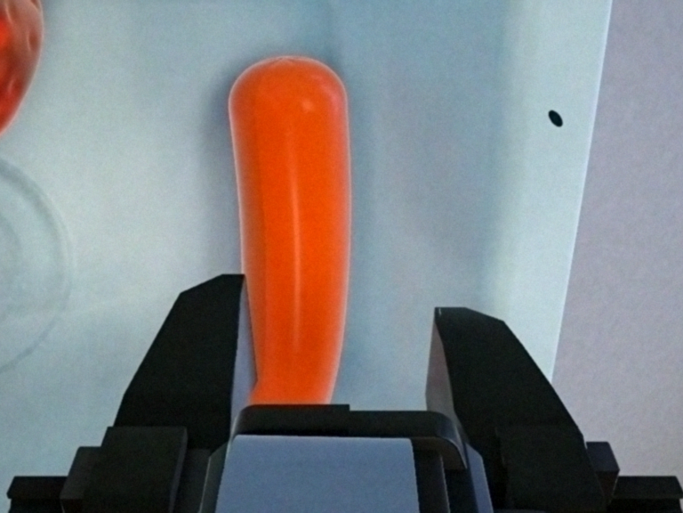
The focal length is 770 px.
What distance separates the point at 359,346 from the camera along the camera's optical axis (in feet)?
0.732

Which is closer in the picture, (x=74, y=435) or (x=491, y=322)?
(x=491, y=322)

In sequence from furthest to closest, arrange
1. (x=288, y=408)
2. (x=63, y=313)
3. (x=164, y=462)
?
(x=63, y=313), (x=164, y=462), (x=288, y=408)

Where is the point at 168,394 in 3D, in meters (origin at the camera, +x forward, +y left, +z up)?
(0.118, 0.027, -0.021)

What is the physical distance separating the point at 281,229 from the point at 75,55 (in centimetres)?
5.5

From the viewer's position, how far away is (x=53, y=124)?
0.161 metres

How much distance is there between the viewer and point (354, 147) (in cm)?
19.2

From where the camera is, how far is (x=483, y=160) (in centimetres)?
15.1

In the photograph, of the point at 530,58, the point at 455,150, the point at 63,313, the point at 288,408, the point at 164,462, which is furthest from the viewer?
the point at 63,313

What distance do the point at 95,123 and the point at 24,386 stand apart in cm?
6.8

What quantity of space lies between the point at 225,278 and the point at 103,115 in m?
0.052

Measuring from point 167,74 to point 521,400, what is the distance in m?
0.103

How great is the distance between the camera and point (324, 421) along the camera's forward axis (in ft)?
0.237

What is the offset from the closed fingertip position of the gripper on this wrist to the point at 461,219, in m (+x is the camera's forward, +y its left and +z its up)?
(0.014, -0.026, 0.024)

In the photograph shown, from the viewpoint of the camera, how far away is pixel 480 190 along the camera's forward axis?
155mm

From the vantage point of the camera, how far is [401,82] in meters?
0.166

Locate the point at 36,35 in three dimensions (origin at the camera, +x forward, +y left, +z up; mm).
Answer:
(127, 51, 37)

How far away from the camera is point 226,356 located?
124mm

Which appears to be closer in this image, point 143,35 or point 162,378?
point 162,378

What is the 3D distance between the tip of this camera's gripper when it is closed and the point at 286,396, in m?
0.046

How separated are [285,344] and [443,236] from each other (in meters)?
0.045

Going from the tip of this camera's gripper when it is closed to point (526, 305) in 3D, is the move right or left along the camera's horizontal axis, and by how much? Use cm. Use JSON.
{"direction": "right", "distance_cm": 4.1}

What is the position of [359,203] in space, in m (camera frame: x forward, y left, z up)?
(0.199, -0.005, 0.014)

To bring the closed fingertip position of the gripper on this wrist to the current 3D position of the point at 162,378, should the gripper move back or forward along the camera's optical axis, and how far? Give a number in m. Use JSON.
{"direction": "back", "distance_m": 0.030}

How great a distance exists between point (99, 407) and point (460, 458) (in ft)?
0.484

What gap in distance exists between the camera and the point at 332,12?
0.178m

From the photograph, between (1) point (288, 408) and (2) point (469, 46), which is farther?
(2) point (469, 46)
